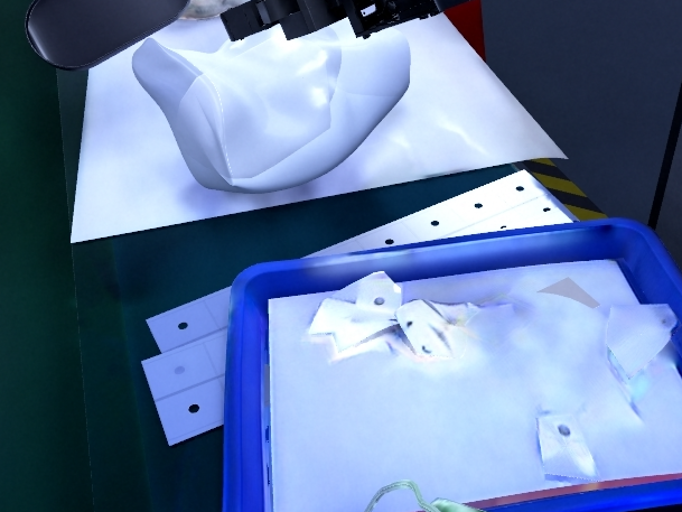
Depth to the crumpled white scrap near (444,340), please. Reply in plain English. -> 55.2 cm, roughly.
Depth reading at pixel (245,447)? Reply in plain English. -> That's 48.8 cm.
i need the depth for the small white scrap near (564,462)
Reply in plain English. -> Close to 46.7 cm.
Estimate the distance from the camera to pixel (220,316). Reply in plain English. -> I'd say 61.8 cm.
What is the distance between pixel (230,438) and pixel (635,495), measured point to point? Reply in plain English. -> Roughly 24.8 cm.
If you stretched a string from the small white scrap near (564,462) straight to the crumpled white scrap near (444,340), how long would it be? Reply in plain English. -> Straight line: 12.6 cm.
